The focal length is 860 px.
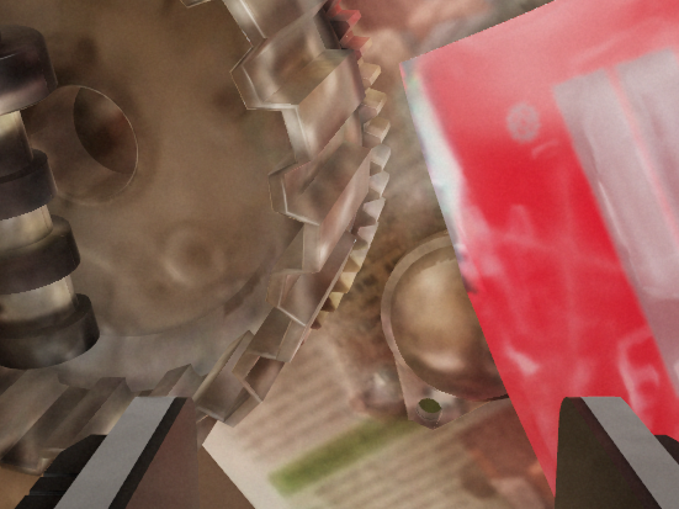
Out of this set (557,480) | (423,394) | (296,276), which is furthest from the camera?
(423,394)

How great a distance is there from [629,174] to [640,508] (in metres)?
0.086

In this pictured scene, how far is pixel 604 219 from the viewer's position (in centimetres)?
15.7

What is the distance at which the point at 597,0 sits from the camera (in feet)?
0.502

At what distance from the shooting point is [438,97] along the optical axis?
0.532 ft

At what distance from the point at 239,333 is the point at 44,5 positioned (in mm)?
75

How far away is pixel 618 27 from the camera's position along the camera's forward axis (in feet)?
0.497

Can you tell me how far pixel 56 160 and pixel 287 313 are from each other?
0.078 meters

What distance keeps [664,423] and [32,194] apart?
13.0 centimetres

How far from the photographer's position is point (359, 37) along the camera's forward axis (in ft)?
0.555

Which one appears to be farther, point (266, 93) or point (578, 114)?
point (578, 114)

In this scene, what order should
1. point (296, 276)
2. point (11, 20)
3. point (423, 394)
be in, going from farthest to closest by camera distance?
1. point (423, 394)
2. point (11, 20)
3. point (296, 276)

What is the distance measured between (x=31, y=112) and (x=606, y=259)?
11.9 cm

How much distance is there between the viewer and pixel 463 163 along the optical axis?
0.536ft

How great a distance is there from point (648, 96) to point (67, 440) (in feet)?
0.423

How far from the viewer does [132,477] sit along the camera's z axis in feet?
0.284

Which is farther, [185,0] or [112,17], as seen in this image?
[112,17]

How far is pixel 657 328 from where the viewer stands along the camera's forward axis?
0.160 m

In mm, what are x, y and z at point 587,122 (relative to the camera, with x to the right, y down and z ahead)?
(45, -24, 155)

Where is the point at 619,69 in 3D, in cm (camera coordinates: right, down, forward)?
(5.0, -3.3, 15.2)

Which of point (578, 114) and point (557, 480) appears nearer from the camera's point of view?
point (557, 480)

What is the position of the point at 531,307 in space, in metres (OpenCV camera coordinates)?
(0.038, 0.010, 0.167)

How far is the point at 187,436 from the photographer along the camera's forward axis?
108 mm
